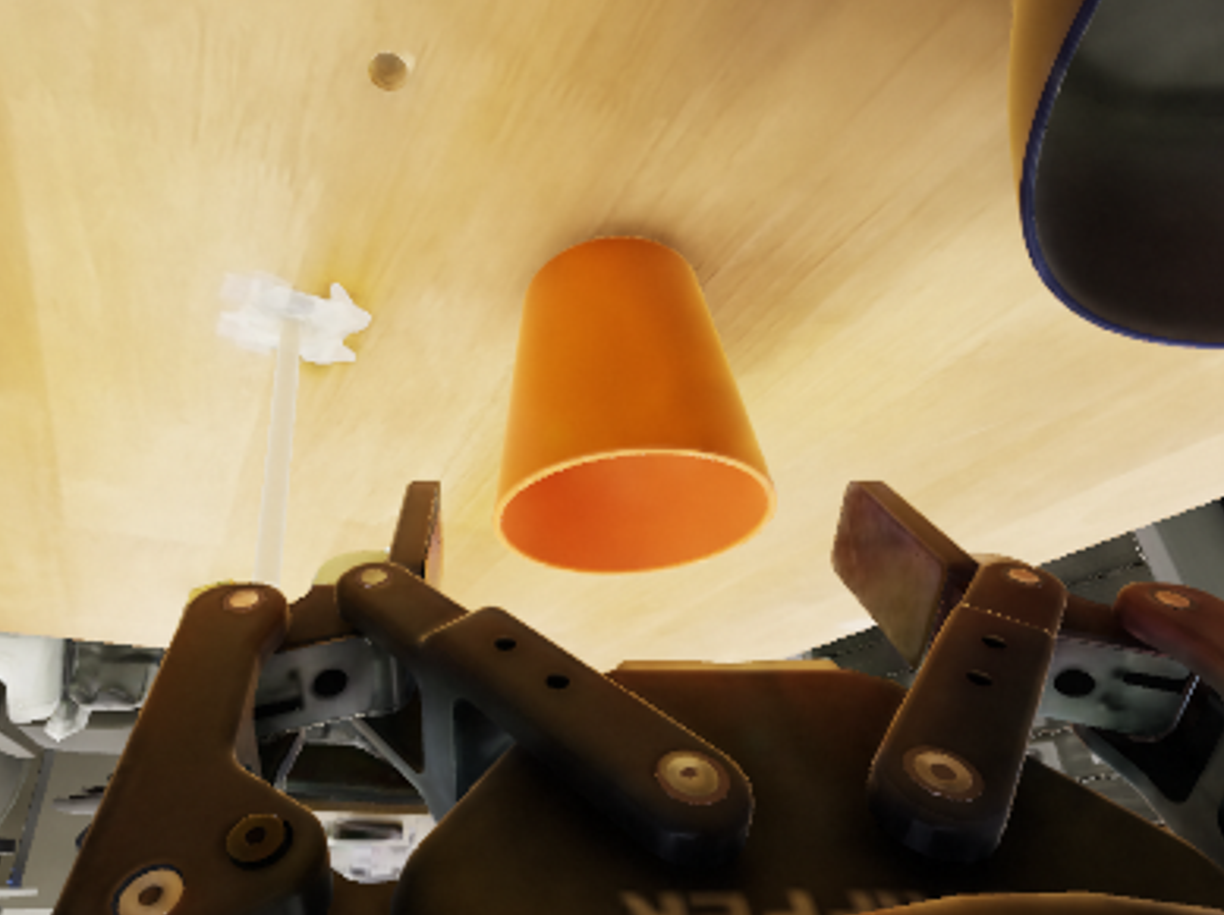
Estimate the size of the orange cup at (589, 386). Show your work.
True span ≈ 10.1 cm
Opposite edges: (544, 264), (657, 571)
Span in pixels = √((657 - 544)² + (571 - 264)²) = 327 px
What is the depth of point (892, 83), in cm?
18.4
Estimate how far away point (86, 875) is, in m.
0.067
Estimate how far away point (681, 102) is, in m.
0.188
